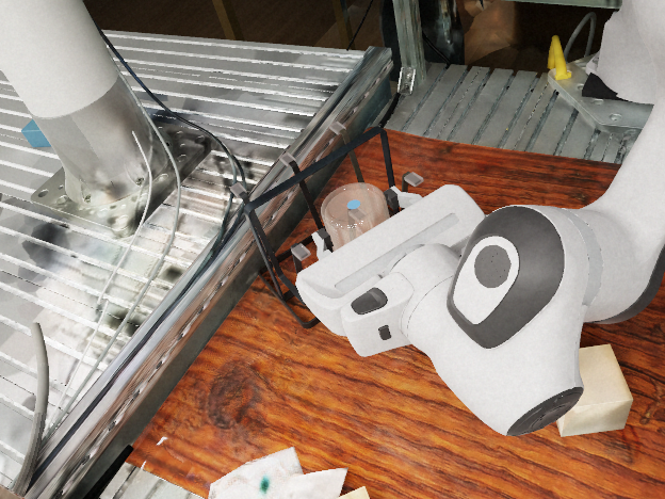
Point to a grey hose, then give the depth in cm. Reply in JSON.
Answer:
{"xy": [44, 369], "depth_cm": 66.1}

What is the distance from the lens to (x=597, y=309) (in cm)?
46.3

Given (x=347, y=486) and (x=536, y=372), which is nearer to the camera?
(x=536, y=372)

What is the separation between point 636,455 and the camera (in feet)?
1.828

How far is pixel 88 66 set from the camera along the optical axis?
0.753m

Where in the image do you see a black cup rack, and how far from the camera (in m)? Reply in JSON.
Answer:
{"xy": [338, 128], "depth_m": 0.754}

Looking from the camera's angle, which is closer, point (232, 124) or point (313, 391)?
point (313, 391)

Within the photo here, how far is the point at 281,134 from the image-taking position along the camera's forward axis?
90.3 cm

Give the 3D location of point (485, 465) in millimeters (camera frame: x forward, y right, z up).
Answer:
(581, 150, -211)

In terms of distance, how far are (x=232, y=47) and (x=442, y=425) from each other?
83.7 cm

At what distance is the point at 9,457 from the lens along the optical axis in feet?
2.040

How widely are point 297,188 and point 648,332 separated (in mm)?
478

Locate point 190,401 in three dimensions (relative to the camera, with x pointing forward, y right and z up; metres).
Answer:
(0.699, -0.167, -0.179)

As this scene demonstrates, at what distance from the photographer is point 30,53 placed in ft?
2.320

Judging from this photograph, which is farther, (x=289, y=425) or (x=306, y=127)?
(x=306, y=127)

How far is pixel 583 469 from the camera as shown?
1.835ft

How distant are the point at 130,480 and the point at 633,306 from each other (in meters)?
0.549

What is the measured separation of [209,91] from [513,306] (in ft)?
2.521

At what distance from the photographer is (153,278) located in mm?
754
